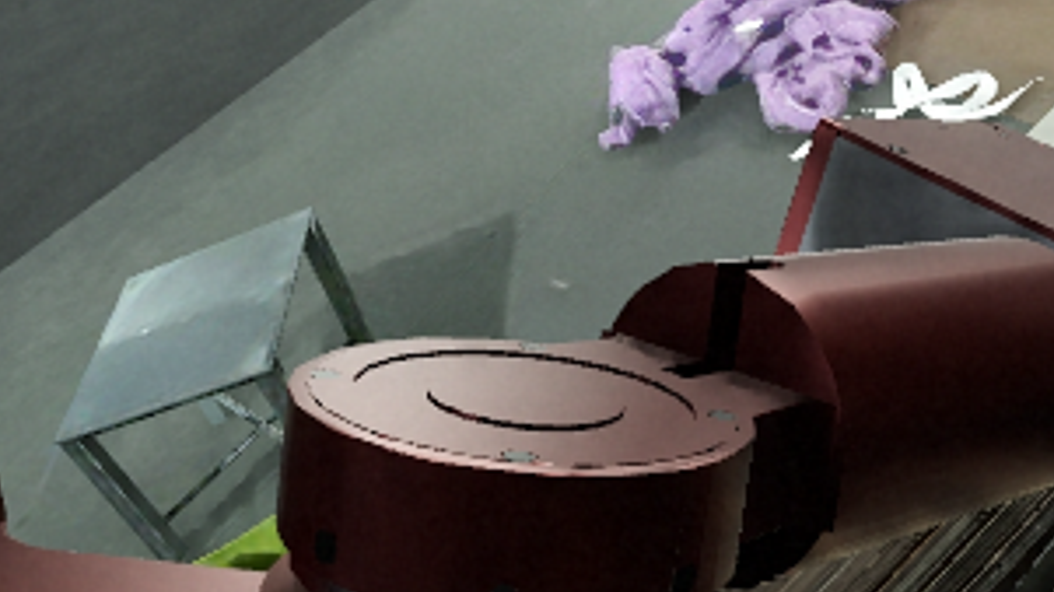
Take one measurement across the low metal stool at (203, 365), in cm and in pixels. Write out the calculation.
Real span ≈ 35.9 cm
Opposite edges: (96, 486), (323, 231)
Span in the image = sqrt((323 - 96)^2 + (486 - 231)^2) = 341 px
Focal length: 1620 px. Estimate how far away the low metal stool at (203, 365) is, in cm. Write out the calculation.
Depth = focal length * real span / span in the image = 1620 * 35.9 / 341 = 170.6 cm
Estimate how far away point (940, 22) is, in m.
2.012
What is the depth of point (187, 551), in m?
1.720
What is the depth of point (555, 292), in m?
1.854
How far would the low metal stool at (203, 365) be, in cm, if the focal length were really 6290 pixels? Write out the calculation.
Depth = focal length * real span / span in the image = 6290 * 35.9 / 341 = 662.2 cm
